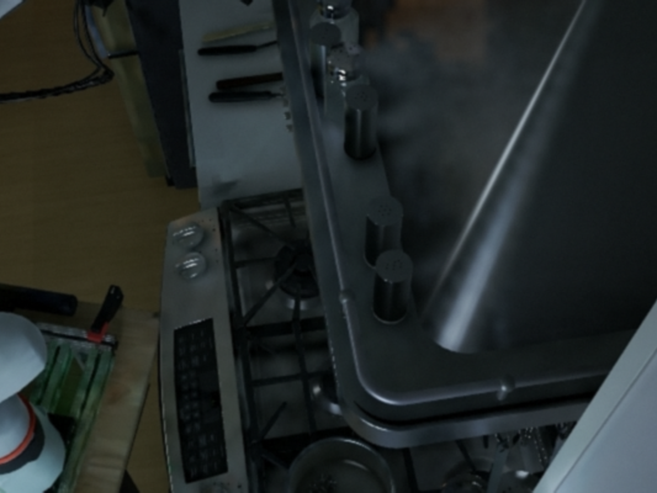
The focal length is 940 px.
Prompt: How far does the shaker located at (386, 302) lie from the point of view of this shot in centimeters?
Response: 82

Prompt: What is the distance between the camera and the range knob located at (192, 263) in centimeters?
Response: 176

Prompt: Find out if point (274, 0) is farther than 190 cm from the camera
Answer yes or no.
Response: no

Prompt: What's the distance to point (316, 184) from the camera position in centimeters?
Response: 93

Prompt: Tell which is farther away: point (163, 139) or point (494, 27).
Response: point (163, 139)

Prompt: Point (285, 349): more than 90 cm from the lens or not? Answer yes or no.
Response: yes

